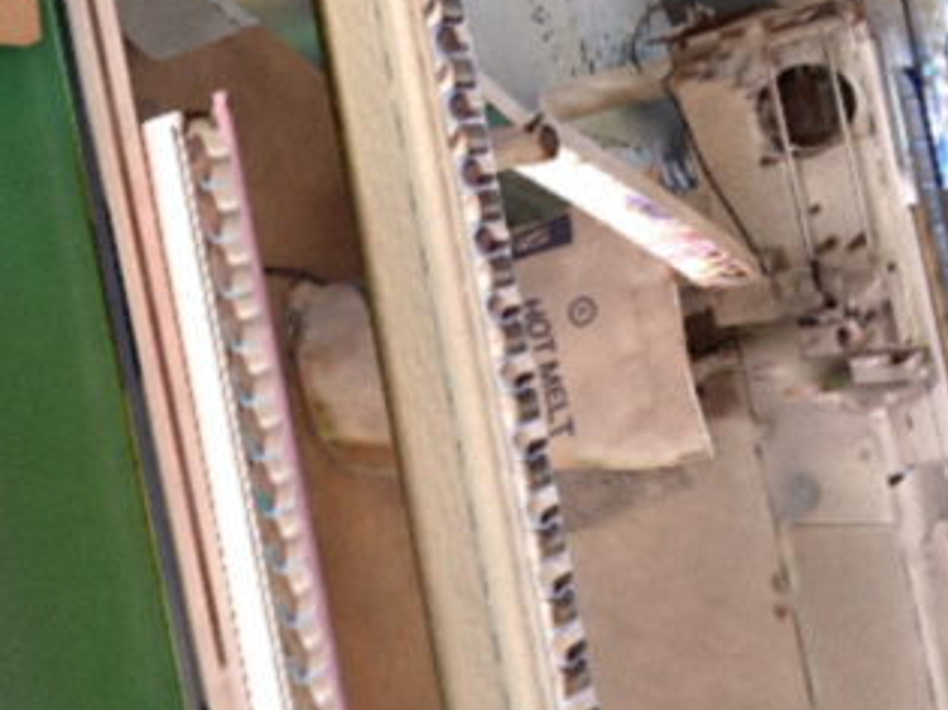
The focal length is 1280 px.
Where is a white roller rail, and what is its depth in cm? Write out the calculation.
Location: (254, 383)
Edges: (217, 517), (306, 500)
Apparent size = √((306 - 217)² + (517 - 500)²) = 91 px
Real size ≈ 6.1 cm
Depth = focal length · real size / apparent size = 1280 · 6.1 / 91 = 85.8 cm
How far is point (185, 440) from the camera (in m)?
0.86
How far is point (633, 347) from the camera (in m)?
1.96
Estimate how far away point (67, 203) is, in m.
0.83
